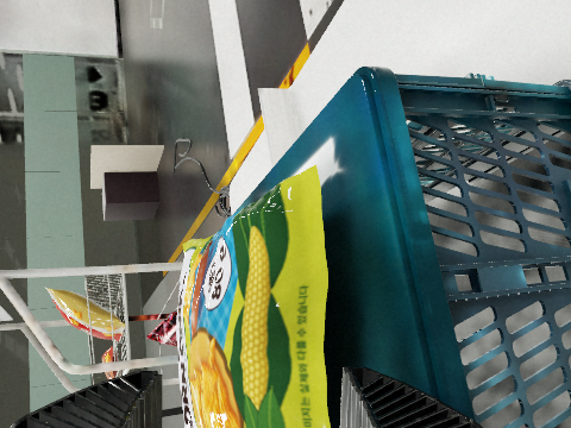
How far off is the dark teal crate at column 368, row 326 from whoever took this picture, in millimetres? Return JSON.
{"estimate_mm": 228}
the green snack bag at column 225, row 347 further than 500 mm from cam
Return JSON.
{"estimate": false}
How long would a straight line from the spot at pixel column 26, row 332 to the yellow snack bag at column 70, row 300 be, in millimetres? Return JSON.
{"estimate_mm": 620}
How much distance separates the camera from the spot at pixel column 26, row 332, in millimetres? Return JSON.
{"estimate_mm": 1838}
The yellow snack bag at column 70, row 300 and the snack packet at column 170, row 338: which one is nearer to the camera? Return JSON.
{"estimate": "yellow snack bag"}
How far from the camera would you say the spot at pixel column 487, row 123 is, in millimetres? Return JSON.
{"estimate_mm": 254}
